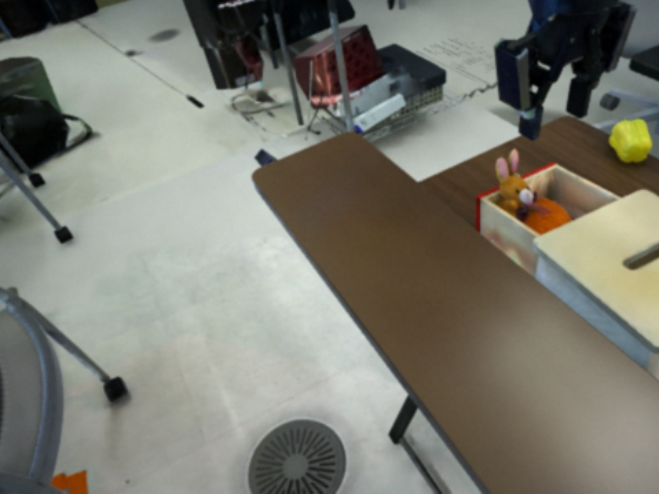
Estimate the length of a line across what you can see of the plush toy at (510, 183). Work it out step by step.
Real span ≈ 7.1 cm
Edges: (497, 159), (528, 214)
Apparent span = √((528 - 497)² + (214 - 159)²) = 63 px
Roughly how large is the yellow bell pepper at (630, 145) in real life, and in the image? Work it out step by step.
Real span ≈ 6.0 cm
Edges: (630, 121), (630, 162)
Apparent span = 162 - 121 = 41 px
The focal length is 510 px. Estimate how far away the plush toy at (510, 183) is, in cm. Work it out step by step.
Depth = focal length × real span / apparent span = 510 × 7.1 / 63 = 57.5 cm
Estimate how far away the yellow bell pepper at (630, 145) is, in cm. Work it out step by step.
Depth = focal length × real span / apparent span = 510 × 6.0 / 41 = 74.6 cm
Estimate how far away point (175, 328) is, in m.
1.55
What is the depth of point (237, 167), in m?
2.17
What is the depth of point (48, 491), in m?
0.78
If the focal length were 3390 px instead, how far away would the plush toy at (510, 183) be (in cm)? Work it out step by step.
Depth = focal length × real span / apparent span = 3390 × 7.1 / 63 = 382.0 cm
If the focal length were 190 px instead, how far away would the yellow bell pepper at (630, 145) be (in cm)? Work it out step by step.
Depth = focal length × real span / apparent span = 190 × 6.0 / 41 = 27.8 cm
